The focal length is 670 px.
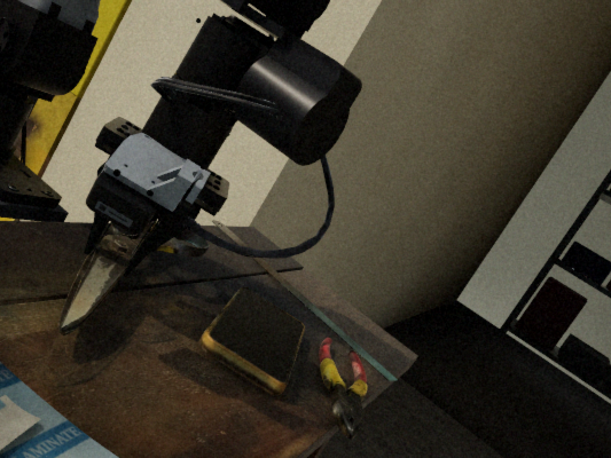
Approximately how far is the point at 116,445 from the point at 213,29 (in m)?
0.282

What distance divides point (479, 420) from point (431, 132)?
41.53 inches

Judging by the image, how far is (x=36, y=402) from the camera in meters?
0.350

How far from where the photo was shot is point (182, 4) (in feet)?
3.577

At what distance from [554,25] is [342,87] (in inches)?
69.15

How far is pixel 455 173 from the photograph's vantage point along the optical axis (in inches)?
79.55

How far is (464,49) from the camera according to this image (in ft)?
4.622

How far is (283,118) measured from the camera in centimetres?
43.3

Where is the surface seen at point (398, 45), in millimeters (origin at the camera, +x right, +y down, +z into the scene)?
(153, -304, 1106)

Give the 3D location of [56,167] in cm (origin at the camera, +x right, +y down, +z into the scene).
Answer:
(-44.4, -11.0, 117.9)

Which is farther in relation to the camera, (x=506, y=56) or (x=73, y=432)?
(x=506, y=56)

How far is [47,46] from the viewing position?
0.564 metres

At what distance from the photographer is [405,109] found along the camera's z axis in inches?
51.78

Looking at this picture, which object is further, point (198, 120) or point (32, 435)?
point (198, 120)

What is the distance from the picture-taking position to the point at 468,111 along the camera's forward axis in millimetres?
1724

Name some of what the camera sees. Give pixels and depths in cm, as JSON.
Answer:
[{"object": "black phone", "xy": [263, 339], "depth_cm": 57.9}]

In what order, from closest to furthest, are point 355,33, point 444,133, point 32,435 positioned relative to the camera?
point 32,435, point 355,33, point 444,133

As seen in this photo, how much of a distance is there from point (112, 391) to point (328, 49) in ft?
2.326
